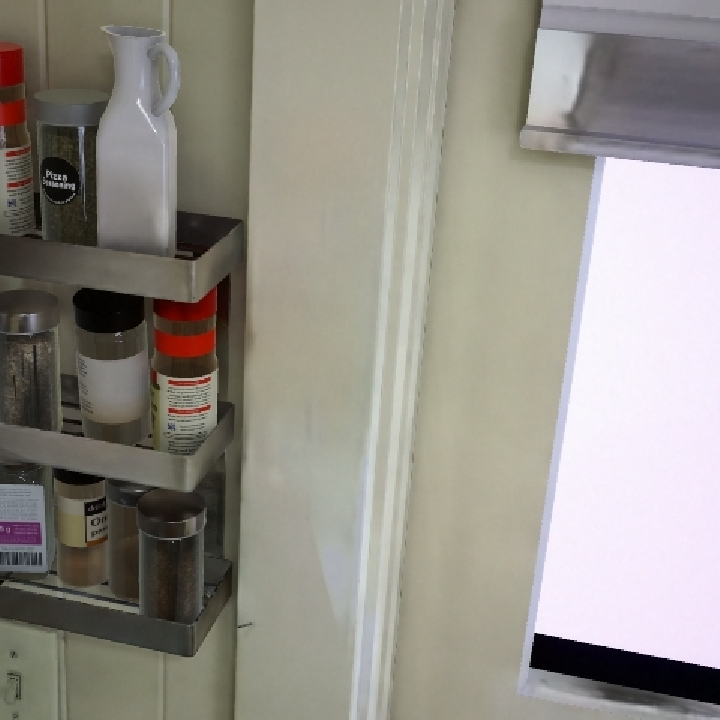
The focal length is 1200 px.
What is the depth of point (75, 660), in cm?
92.5
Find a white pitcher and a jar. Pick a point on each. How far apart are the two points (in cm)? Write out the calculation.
White pitcher: pixel (135, 147), depth: about 66.8 cm
Jar: pixel (27, 506), depth: about 81.6 cm
Difference in the image plane: about 24.0 cm
Depth difference = 81.6 - 66.8 = 14.8 cm
Total distance = sqrt(difference in the image plane^2 + depth difference^2) = sqrt(24.0^2 + 14.8^2) = 28.2 cm
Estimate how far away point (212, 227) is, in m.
0.756
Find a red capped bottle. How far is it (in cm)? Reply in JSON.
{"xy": [3, 83], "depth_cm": 71.3}
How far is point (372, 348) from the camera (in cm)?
74.2
